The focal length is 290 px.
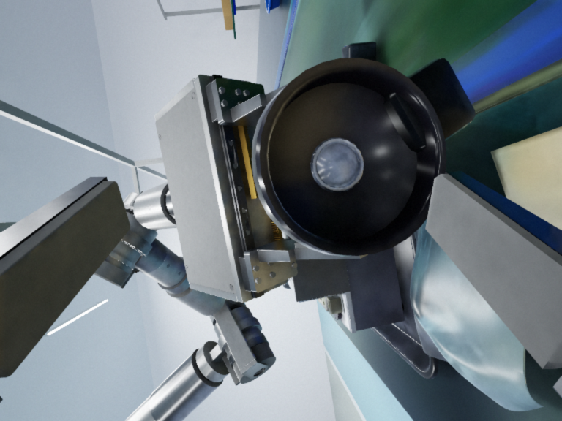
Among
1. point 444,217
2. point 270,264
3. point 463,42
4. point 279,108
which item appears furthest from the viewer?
point 463,42

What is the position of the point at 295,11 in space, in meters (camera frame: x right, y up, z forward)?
(0.037, 0.511, 0.746)

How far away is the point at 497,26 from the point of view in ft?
0.696

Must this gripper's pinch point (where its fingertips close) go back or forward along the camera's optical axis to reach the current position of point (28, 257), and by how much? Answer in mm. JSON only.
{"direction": "back", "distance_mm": 30}

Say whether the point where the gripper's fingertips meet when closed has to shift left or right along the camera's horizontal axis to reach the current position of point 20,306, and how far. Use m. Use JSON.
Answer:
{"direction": "left", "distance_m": 0.040}

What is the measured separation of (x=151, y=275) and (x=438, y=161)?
37.4cm

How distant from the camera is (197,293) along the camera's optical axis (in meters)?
0.453

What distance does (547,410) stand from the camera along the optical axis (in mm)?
217

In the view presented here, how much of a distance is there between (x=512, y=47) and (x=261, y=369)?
553 millimetres

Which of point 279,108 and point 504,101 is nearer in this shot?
point 279,108

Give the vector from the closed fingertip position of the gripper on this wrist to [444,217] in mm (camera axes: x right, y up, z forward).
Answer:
(40, -4, -7)

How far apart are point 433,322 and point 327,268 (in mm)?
162

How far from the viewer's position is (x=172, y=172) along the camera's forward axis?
0.780 ft

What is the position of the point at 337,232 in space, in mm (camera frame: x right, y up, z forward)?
(24, -10, 124)

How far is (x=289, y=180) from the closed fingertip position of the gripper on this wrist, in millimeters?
48

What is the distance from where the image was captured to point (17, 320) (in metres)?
0.045

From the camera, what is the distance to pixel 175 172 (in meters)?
0.232

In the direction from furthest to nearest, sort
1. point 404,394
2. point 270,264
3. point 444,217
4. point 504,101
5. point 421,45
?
point 404,394
point 421,45
point 504,101
point 270,264
point 444,217

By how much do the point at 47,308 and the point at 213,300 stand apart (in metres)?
0.468

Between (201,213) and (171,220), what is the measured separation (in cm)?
7.1

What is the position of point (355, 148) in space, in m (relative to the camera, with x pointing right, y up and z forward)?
(0.033, 0.028, 0.131)

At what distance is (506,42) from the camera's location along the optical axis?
0.202 meters

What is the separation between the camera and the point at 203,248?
221 mm

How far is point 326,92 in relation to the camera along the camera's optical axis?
0.400 ft

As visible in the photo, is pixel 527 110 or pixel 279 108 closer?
pixel 279 108

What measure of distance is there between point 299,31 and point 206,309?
69.8 centimetres
